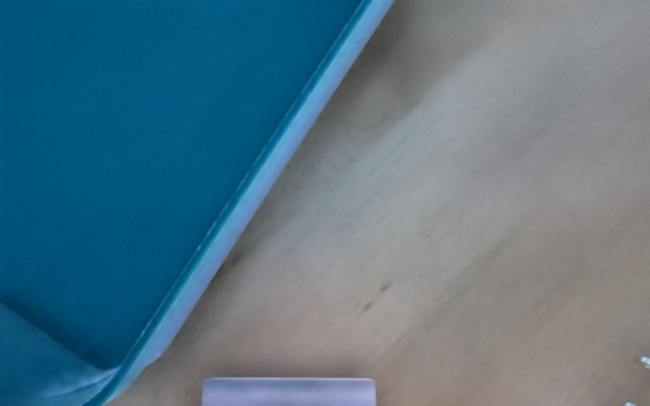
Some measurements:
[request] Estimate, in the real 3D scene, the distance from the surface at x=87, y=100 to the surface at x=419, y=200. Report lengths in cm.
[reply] 10.5 cm
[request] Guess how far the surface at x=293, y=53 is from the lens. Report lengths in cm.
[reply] 21.4 cm
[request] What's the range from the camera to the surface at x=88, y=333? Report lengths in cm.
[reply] 19.2 cm
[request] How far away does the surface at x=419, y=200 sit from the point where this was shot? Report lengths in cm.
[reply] 20.5 cm
